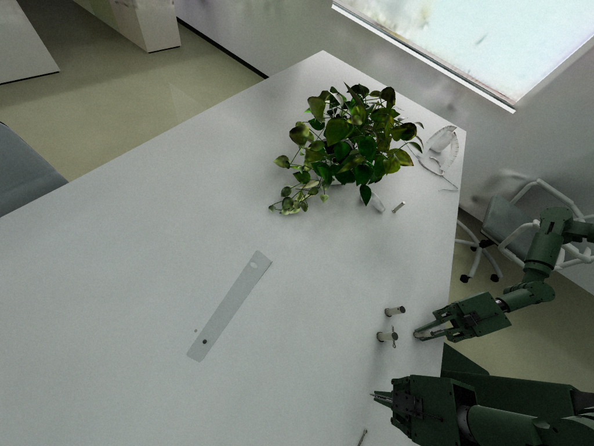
**Question:** How far off is the point at (325, 410) from whoever took this picture? Round it.
**Answer:** The range from the camera to the point at (325, 410) is 48cm.

**Question:** What is the direct line distance between the green plant at (337, 158) and the flat grey strip at (200, 345)? Round it.
**Answer:** The segment joining the green plant at (337, 158) and the flat grey strip at (200, 345) has a length of 61cm.

**Question:** Can you measure the point at (167, 194) to the point at (75, 331)? Round it.
**Answer:** The direct distance between the point at (167, 194) and the point at (75, 331) works out to 38cm.

**Question:** I'm trying to tell which is farther from the camera, the flat grey strip at (200, 345) or the point at (274, 236).
**Answer:** Of the two, the flat grey strip at (200, 345) and the point at (274, 236), the farther is the point at (274, 236).

**Question:** Estimate how far from the lens the point at (142, 208) is. Round it.
**Answer:** Seen from the camera, the point at (142, 208) lies at a depth of 60cm.

**Question:** Give me the range from the camera to the point at (75, 331). Round it.
**Answer:** From the lens, the point at (75, 331) is about 44cm away.

**Question:** The point at (120, 244) — depth? Round it.
**Answer:** The point at (120, 244) appears at a camera distance of 54cm.

**Question:** Please tell me the depth of the green plant at (337, 158) as seen from the camera. Round it.
**Answer:** As far as I can tell, the green plant at (337, 158) is 64cm from the camera.

